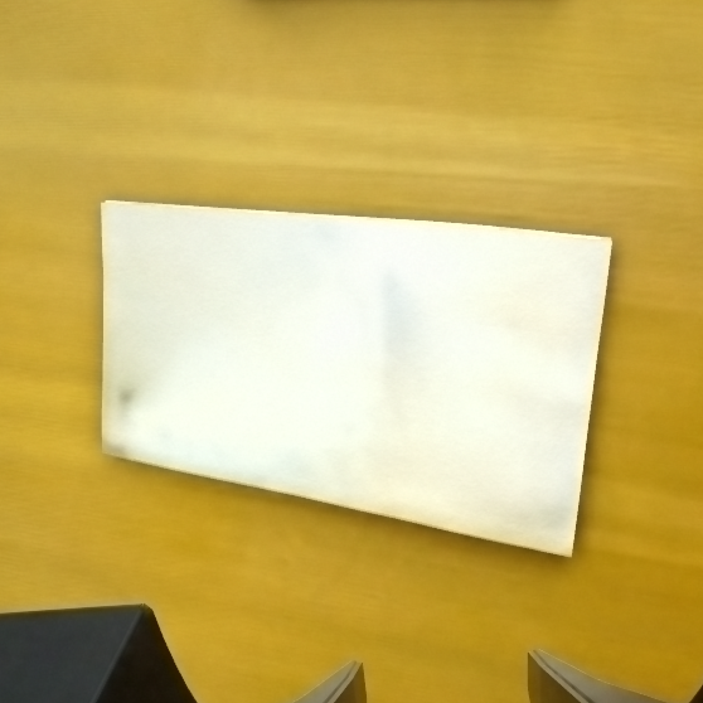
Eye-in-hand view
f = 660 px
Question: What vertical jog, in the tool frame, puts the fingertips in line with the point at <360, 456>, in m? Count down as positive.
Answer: 0.023

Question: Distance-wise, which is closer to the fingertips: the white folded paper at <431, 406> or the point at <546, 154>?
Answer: white folded paper

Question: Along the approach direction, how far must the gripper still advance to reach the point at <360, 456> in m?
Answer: 0.109

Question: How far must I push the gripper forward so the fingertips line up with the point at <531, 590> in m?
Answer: 0.085

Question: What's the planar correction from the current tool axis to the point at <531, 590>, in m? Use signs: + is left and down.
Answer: -0.038, 0.065

